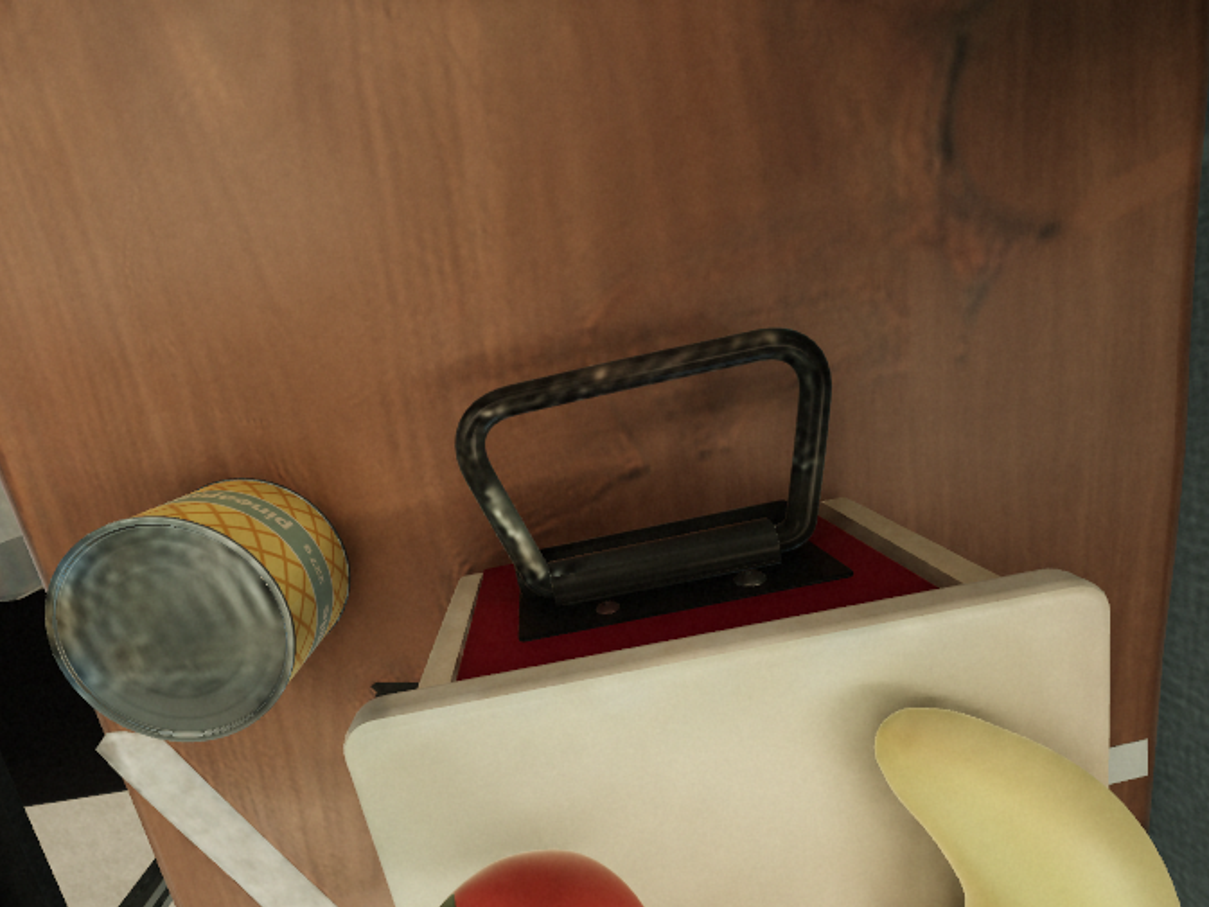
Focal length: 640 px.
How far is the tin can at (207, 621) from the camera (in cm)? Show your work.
Actual span ≈ 6.5 cm
Opposite edges: (160, 504), (249, 725)
Span in pixels = sqrt((249 - 160)^2 + (725 - 504)^2) = 238 px
Depth = focal length * actual span / span in pixels = 640 * 6.5 / 238 = 17.5 cm
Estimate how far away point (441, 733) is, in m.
0.125
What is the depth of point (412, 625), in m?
0.229
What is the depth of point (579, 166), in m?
0.191
